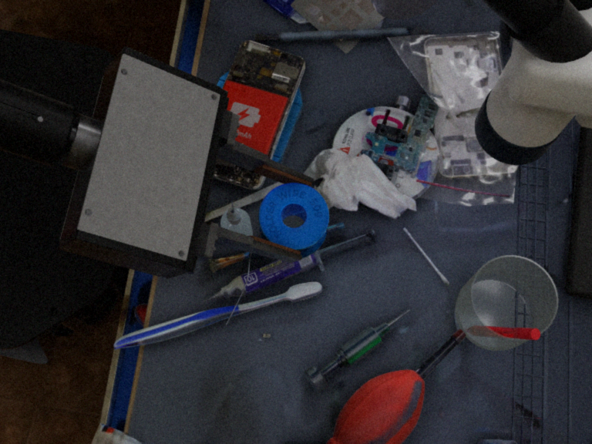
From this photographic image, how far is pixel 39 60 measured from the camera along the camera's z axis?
3.937ft

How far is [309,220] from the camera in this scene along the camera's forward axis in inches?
22.14

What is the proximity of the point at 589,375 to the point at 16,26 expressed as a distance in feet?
4.706

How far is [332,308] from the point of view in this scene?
659 mm

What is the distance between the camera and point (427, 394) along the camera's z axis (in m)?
0.634

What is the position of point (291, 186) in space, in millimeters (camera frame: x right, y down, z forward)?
(-3, -29, 571)

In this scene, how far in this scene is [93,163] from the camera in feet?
1.530

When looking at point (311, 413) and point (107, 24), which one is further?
point (107, 24)

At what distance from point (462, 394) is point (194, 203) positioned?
308 millimetres

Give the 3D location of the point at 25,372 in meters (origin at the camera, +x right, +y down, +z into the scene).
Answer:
(-0.518, 0.289, 1.356)

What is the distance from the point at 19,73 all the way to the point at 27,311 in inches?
16.12

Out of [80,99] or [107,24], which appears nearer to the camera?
[80,99]

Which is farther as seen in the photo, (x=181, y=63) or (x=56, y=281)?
(x=56, y=281)

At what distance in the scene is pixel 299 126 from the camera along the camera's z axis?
2.355ft

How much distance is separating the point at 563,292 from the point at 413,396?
0.188 meters

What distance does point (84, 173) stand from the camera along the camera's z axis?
18.96 inches

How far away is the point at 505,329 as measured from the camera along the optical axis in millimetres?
591
